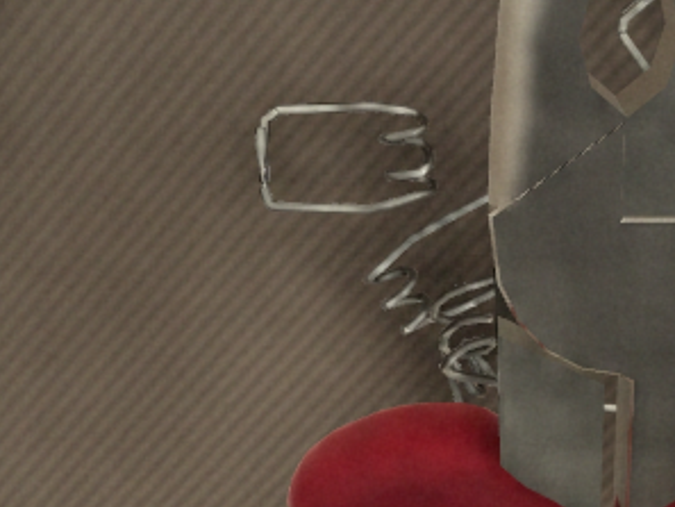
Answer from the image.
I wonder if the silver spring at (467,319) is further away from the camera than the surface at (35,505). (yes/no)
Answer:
no
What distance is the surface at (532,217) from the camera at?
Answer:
3.4 in
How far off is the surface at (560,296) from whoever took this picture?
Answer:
3.4 in
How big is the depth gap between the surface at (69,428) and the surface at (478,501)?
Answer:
3.1 in
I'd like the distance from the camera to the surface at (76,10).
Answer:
6.1 in
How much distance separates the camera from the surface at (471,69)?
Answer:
5.9 in
